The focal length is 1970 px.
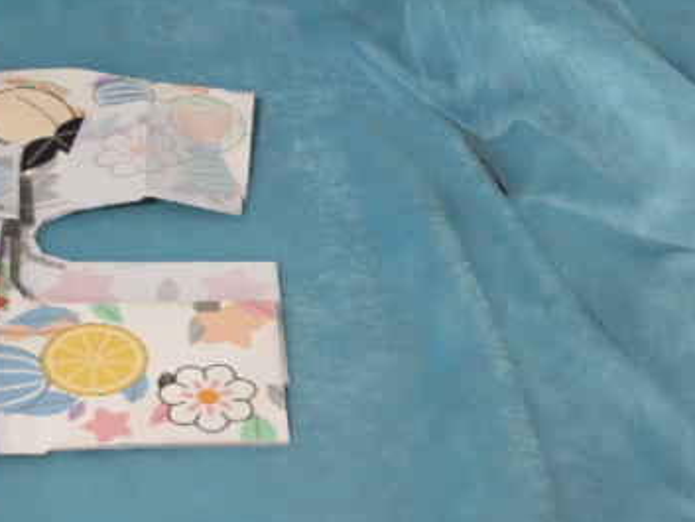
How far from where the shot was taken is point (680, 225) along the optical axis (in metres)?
0.966

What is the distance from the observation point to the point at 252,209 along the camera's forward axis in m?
1.041

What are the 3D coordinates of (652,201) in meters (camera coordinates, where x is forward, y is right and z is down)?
(0.977, 0.150, -0.029)

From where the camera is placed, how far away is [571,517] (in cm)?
85.5

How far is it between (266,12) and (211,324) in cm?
30.5

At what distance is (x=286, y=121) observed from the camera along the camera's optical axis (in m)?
1.109

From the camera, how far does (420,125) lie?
109.7 centimetres

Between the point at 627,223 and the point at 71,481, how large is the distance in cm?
30.1

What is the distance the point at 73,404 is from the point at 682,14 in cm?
38.4

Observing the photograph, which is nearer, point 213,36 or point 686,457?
point 686,457

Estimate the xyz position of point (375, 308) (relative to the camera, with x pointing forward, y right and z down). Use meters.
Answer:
(0.977, 0.014, 0.023)

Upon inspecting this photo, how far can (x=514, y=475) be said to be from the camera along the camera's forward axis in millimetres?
865

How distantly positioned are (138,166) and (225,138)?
0.062 meters

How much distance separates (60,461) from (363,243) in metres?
0.218

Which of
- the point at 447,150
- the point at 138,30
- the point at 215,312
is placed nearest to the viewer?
the point at 215,312

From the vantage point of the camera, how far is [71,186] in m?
1.034

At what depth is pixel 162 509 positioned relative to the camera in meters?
0.860

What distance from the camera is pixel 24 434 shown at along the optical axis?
34.84 inches

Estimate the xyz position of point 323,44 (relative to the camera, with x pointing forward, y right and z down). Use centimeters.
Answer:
(116.3, -1.4, -12.8)

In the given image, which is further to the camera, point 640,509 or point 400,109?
point 400,109

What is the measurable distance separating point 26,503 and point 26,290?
144mm

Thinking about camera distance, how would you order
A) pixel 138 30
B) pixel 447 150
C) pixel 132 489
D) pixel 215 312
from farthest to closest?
pixel 138 30, pixel 447 150, pixel 215 312, pixel 132 489
